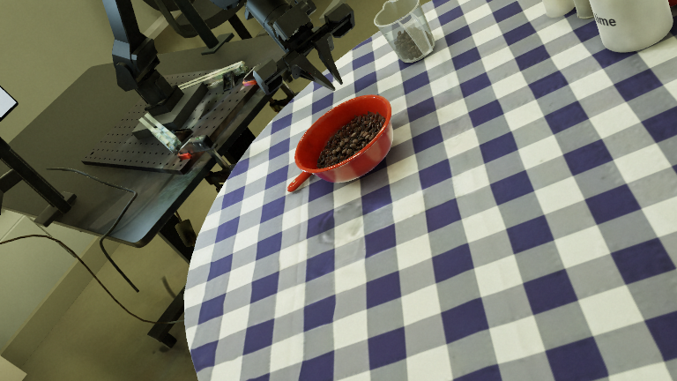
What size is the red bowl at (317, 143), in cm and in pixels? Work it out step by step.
Physical size ≈ 14.6 cm
Edge pixels: (304, 171), (391, 113)
Size in pixels = √((391 - 304)² + (171 - 113)²) = 105 px
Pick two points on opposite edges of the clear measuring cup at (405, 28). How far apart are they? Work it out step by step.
Physical size ≈ 7.5 cm
Edge pixels: (384, 37), (427, 21)
Size in pixels = √((427 - 384)² + (37 - 21)²) = 46 px
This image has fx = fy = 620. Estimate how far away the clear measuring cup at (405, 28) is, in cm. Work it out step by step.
Depth = focal length × physical size / size in pixels = 620 × 7.5 / 46 = 101.1 cm
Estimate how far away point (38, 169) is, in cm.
163.6
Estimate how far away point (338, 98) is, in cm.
110.8
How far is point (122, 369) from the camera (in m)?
2.173
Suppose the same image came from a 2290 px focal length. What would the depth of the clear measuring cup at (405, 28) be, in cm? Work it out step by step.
Depth = focal length × physical size / size in pixels = 2290 × 7.5 / 46 = 373.4 cm
